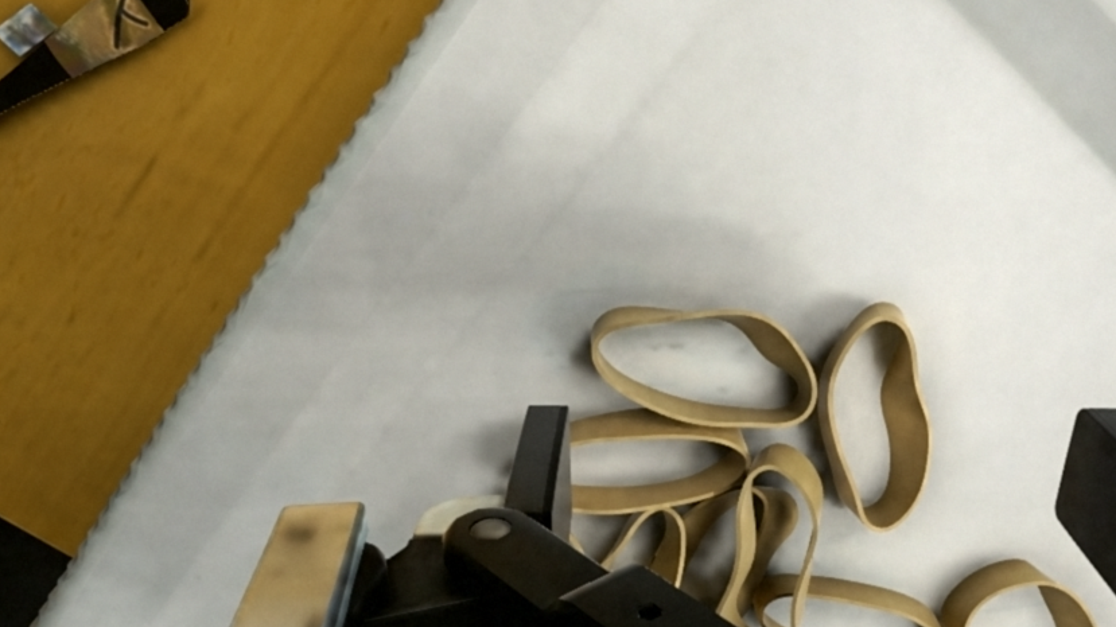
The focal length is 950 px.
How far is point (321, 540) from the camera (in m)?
0.11
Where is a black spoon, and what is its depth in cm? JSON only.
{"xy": [116, 27], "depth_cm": 31.9}
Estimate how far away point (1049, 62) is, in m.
0.19
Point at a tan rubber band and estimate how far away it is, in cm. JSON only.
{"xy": [700, 413], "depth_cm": 21.7}
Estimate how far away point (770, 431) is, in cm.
22.7
